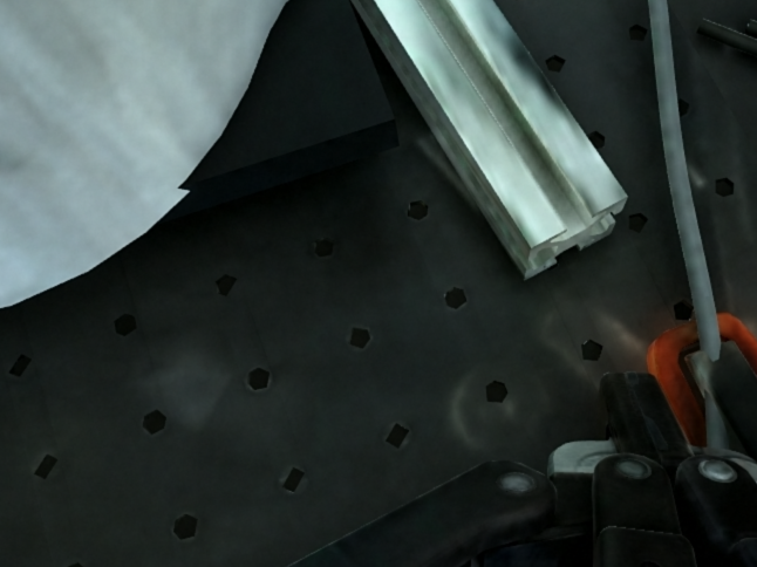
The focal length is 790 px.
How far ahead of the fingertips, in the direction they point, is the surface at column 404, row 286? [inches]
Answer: Along where the gripper points, the separation between its tips and the surface at column 404, row 286 is 1.4 inches.
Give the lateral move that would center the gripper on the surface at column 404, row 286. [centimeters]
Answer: To line the gripper up with the surface at column 404, row 286, it needs to move 5.0 centimeters to the left.
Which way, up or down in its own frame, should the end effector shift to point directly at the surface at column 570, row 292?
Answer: In the tool frame, pointing straight at the surface at column 570, row 292 requires the gripper to move up.
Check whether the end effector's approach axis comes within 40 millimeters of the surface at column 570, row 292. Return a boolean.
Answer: True
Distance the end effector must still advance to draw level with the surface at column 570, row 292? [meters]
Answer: In the pointing direction, the distance still to close between the jaws and the surface at column 570, row 292 is 0.035 meters.
